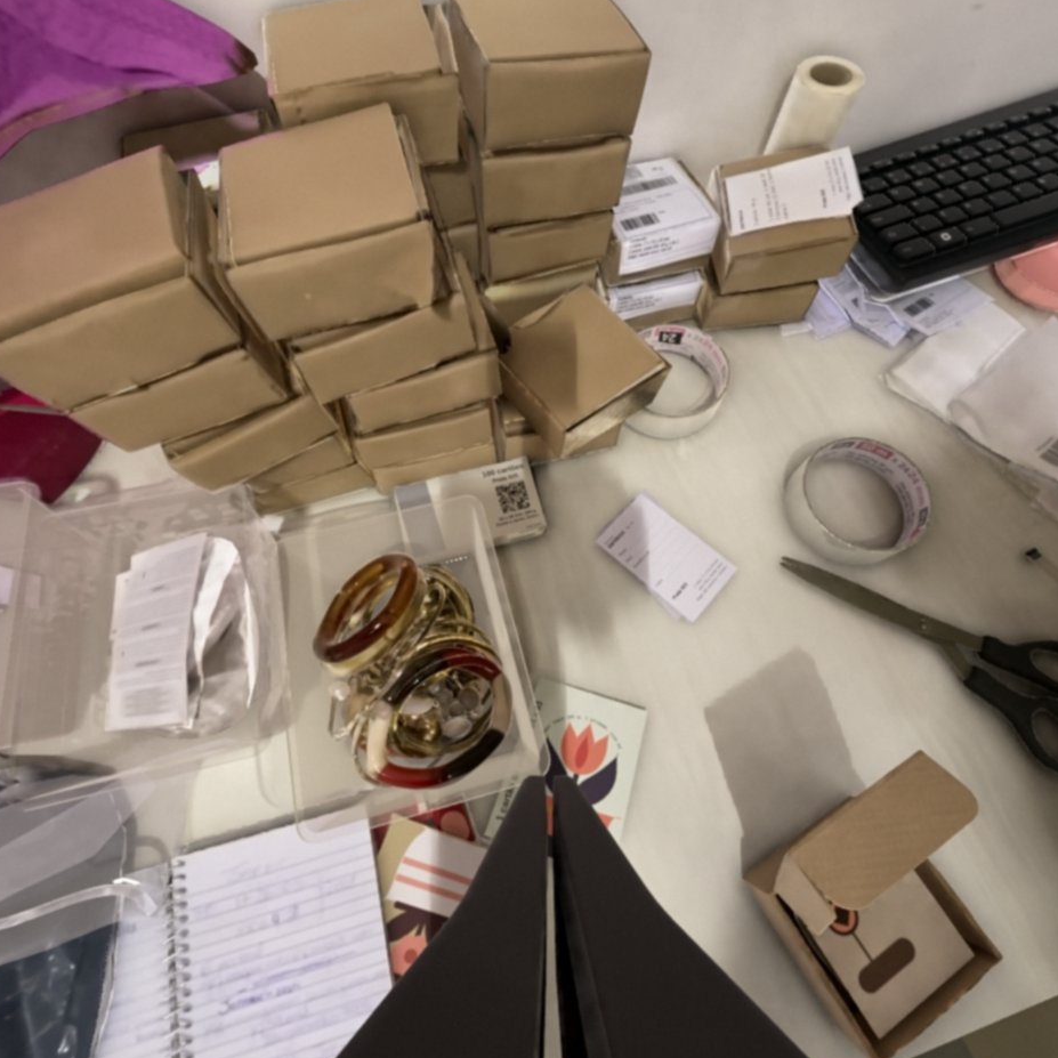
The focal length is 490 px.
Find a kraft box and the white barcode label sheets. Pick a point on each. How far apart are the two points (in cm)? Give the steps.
Kraft box: at (565, 346), depth ≈ 29.0 cm
White barcode label sheets: at (1047, 420), depth ≈ 32.6 cm
Difference in the image plane ≈ 32.6 cm
Depth difference = 32.6 − 29.0 = 3.6 cm
Straight-line distance = √(difference in the image plane² + depth difference²) = √(32.6² + 3.6²) = 32.8 cm
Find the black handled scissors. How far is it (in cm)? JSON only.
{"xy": [1009, 707], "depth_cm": 27.7}
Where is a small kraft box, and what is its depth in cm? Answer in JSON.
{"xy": [934, 814], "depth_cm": 17.8}
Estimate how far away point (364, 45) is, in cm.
21.4
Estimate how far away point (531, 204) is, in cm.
26.9
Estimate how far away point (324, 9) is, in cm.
22.7
